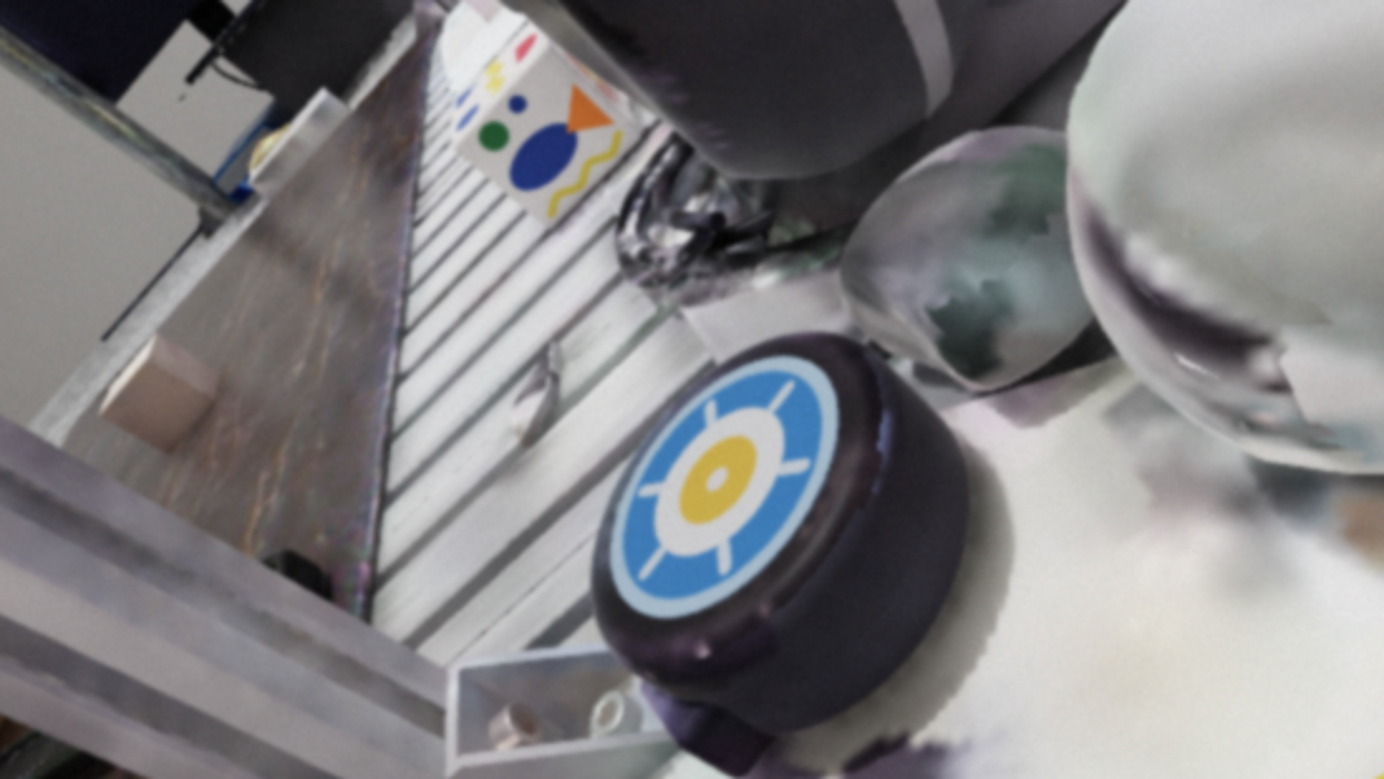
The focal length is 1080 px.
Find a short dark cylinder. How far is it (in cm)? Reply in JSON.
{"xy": [853, 560], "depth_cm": 16.7}
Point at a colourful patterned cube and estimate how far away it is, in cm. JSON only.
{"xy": [525, 142], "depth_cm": 43.0}
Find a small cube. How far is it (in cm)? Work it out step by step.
Position in the image: (162, 397)
Edges: (135, 435), (188, 353)
Span in pixels = √((188 − 135)² + (435 − 353)²) = 98 px
Real span ≈ 6.6 cm
Distance from the camera = focal length × real span ÷ span in pixels = 1080 × 6.6 ÷ 98 = 72.7 cm
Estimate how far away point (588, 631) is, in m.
0.26
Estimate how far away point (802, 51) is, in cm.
19.4
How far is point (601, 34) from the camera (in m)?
0.19
